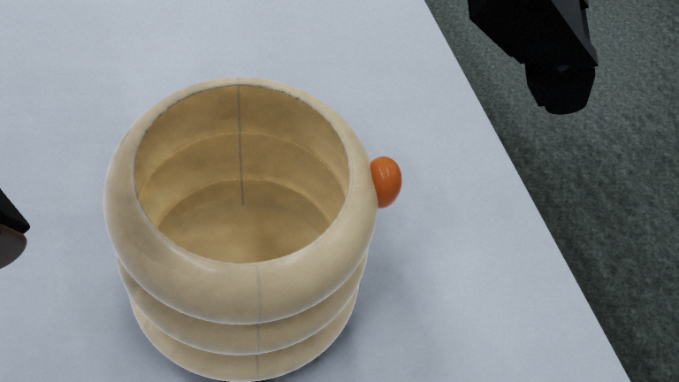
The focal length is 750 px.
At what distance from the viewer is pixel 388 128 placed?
0.416m

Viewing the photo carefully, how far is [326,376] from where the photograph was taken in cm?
33.6

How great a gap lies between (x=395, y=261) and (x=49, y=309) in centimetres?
16.3

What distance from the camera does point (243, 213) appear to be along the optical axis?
37.5 centimetres

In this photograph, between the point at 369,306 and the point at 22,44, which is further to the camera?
the point at 22,44

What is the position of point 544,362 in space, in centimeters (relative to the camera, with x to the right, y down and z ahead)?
(9.5, 8.0, 34.9)

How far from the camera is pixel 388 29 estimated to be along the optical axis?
0.458 m

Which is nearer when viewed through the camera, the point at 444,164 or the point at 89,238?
the point at 89,238

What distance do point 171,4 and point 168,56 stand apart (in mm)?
42

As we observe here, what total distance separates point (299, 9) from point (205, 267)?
25.0cm

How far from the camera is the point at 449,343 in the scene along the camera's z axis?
35.0 cm

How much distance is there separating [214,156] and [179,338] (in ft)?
0.306

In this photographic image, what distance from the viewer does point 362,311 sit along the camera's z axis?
0.355 metres

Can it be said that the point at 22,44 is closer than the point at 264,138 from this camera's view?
No

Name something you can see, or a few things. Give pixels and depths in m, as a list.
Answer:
- cream stacked ring pen holder (238, 211): 0.376 m

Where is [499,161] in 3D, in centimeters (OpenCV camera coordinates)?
(8.7, -1.6, 41.0)

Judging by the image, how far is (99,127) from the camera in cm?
40.0

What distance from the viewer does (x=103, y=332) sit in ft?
1.110
